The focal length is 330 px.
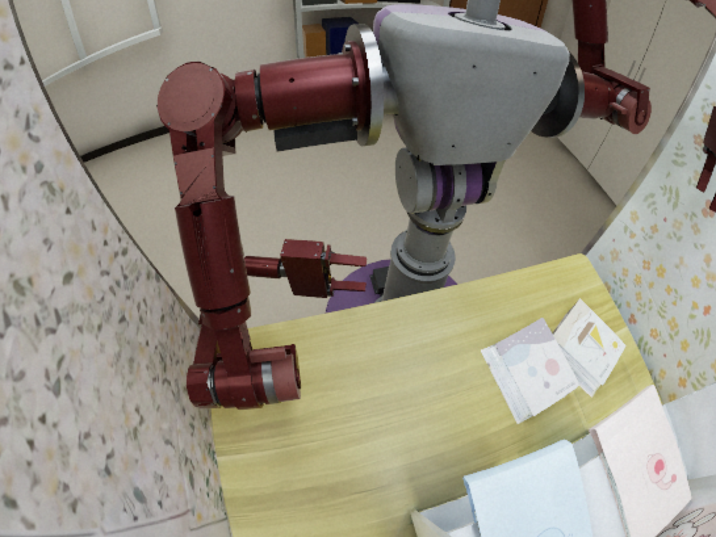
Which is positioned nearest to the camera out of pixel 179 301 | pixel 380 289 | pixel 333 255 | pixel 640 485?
pixel 640 485

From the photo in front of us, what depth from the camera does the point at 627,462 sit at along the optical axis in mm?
276

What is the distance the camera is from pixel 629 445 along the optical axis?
0.289 meters

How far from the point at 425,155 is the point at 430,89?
11.5cm

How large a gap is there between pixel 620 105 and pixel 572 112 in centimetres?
17.9

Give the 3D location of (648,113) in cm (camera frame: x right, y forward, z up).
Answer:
(57.4, 41.3, 30.8)

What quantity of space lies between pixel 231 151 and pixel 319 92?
0.170 metres

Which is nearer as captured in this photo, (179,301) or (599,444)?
(599,444)

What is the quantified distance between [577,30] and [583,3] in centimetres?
6.8

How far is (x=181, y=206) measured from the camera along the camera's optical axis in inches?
12.56

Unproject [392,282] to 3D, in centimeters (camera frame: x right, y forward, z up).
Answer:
(8.8, 84.0, -3.7)

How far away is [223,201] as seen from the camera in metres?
0.332

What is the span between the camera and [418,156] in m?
0.461

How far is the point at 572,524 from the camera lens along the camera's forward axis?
24.3cm

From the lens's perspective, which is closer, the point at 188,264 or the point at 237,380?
the point at 188,264

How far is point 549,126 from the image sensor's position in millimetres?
457

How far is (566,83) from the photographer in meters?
0.384
